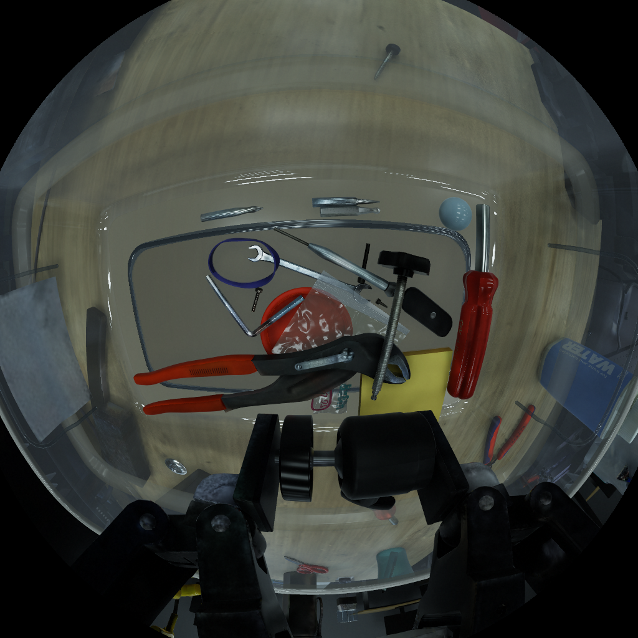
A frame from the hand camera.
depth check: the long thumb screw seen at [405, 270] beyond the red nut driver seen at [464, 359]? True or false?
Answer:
False.
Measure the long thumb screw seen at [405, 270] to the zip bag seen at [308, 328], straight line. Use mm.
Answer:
75 millimeters.
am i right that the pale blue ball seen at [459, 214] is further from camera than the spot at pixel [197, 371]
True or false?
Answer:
False.
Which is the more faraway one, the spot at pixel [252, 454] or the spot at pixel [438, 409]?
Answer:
The spot at pixel [438, 409].
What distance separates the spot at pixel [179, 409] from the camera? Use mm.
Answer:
177 millimeters.
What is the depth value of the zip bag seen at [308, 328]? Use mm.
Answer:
166 millimeters.
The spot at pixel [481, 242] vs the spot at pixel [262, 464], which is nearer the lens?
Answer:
The spot at pixel [262, 464].
